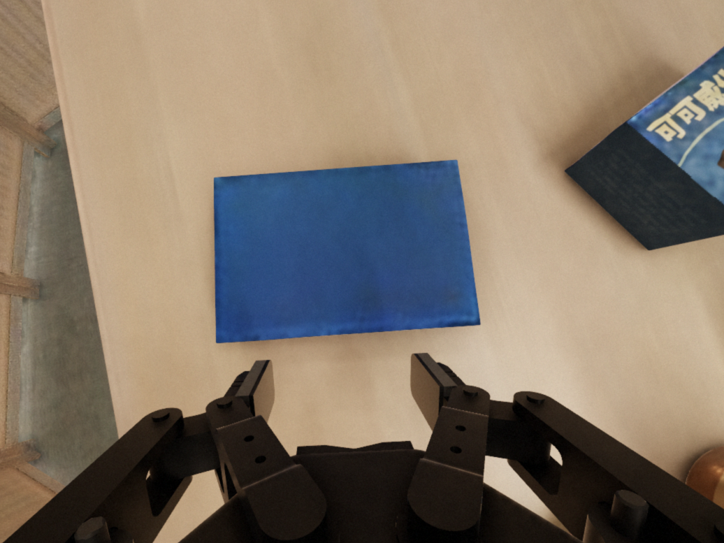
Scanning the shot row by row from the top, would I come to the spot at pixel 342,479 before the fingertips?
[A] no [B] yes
A

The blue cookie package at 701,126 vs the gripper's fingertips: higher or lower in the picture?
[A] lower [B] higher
B

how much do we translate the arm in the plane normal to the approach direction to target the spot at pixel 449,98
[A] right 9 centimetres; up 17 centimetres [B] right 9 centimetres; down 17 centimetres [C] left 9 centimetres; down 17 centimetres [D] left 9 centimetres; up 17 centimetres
A

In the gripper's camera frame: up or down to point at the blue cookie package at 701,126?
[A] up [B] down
A

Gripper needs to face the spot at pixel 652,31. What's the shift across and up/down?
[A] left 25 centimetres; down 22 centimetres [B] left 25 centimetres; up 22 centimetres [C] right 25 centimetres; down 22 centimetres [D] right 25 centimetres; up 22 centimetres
D

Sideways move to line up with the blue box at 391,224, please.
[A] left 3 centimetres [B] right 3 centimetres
B

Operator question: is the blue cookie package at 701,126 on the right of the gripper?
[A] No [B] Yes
B

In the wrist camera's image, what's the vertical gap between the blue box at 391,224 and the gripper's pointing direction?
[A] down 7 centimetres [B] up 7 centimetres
B

